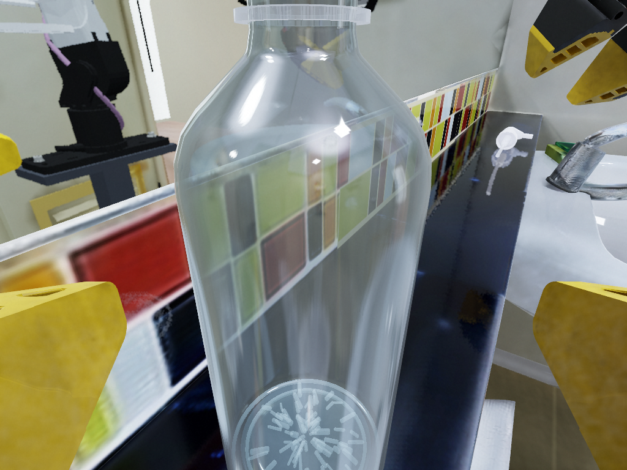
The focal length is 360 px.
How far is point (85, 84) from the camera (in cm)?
10.1
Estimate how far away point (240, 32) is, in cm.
14.5
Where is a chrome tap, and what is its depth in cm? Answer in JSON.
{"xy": [599, 140], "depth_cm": 54.9}
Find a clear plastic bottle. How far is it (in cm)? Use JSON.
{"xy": [266, 214], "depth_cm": 6.7}
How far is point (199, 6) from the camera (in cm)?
12.6
